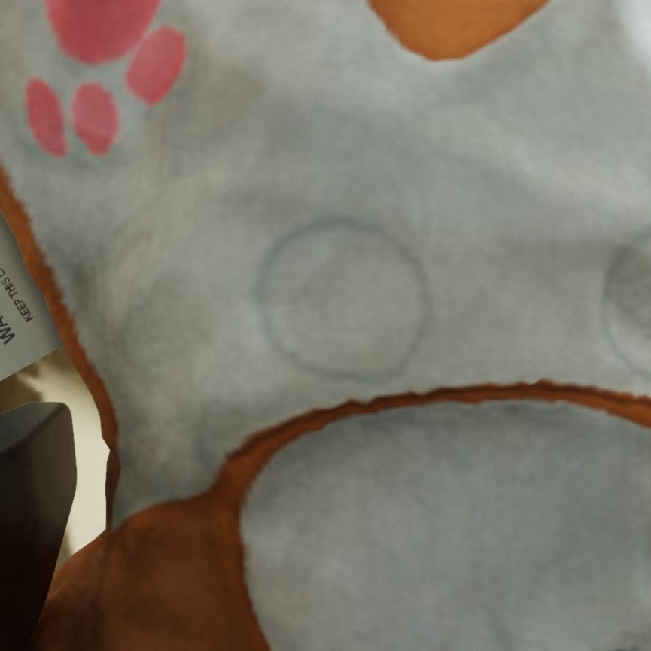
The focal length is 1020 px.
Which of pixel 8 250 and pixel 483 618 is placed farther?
pixel 8 250

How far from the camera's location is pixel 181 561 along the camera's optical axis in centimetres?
9.0

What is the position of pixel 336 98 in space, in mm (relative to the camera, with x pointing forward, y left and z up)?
(81, -1, 18)

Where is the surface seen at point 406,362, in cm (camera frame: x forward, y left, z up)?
(7.9, -0.6, -0.3)

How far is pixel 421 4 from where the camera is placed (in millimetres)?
89

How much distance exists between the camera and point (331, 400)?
0.081m

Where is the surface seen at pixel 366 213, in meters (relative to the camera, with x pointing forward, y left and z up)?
(0.080, -0.003, 0.009)

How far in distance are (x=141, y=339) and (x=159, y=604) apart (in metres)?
0.023

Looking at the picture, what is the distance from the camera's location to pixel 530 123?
8.3 cm

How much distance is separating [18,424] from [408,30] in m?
0.052

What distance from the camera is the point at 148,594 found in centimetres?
9.0

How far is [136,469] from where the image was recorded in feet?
0.312

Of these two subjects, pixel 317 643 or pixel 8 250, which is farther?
pixel 8 250

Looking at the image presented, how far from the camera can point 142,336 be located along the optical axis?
0.089m

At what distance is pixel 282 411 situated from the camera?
8.2cm

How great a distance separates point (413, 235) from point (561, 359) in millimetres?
15

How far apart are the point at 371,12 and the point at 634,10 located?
24mm

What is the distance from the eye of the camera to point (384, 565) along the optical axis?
0.080 m

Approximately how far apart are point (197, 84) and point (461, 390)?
34 mm

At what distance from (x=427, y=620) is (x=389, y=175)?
1.37 inches

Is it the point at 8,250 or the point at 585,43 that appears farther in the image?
the point at 8,250
